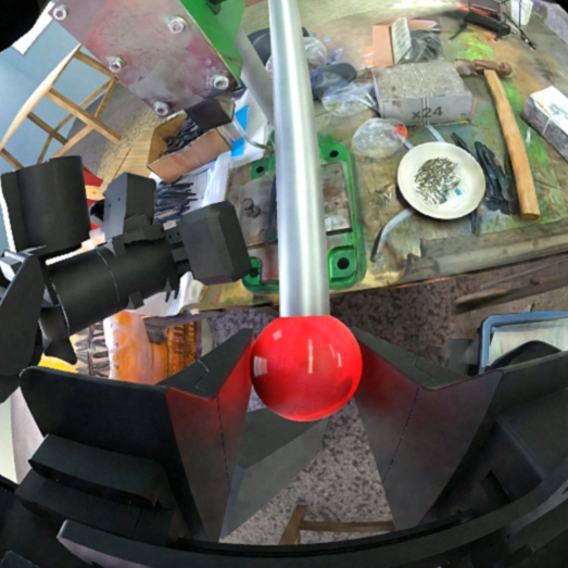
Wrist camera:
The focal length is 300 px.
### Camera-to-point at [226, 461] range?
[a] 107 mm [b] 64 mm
b

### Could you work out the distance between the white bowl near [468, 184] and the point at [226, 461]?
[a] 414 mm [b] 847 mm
a

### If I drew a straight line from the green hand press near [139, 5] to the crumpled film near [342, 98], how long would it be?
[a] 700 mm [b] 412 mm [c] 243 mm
b

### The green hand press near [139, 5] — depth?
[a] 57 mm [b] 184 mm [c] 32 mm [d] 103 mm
d

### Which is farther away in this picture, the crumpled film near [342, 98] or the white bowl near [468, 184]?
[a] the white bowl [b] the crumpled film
b

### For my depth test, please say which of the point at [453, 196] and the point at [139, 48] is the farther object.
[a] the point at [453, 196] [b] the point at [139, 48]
a

